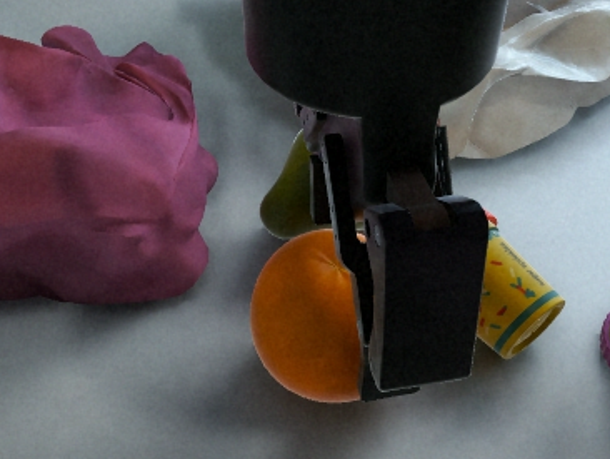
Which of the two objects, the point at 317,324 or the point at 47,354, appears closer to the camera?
the point at 317,324

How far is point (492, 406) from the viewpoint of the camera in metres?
0.302

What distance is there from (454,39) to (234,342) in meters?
0.196

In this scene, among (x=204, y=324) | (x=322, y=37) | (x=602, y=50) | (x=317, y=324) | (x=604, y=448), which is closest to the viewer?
(x=322, y=37)

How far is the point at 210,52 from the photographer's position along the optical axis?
1.709ft

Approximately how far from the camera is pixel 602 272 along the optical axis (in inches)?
14.12

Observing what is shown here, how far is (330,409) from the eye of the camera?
300 millimetres

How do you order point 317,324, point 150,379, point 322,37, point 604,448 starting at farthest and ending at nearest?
point 150,379 > point 604,448 > point 317,324 > point 322,37

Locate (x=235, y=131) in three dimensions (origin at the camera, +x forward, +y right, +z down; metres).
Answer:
(0.448, -0.044, -0.063)

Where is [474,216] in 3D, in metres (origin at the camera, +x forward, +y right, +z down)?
(0.171, 0.041, -0.003)

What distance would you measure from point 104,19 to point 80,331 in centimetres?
32.2

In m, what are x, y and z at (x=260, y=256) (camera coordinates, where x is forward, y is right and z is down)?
(0.366, -0.023, 0.014)

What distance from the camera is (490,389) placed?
1.011ft

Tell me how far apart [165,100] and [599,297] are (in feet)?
0.859

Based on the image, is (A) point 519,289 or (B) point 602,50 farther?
(B) point 602,50

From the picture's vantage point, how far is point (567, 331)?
33.1 cm

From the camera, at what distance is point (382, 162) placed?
7.53 inches

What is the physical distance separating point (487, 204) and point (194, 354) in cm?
18.6

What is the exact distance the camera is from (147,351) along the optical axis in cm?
32.2

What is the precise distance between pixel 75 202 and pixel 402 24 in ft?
0.592

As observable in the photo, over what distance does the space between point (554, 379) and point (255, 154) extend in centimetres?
21.5

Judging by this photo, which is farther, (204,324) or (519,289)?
(204,324)

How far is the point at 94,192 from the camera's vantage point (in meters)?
0.298
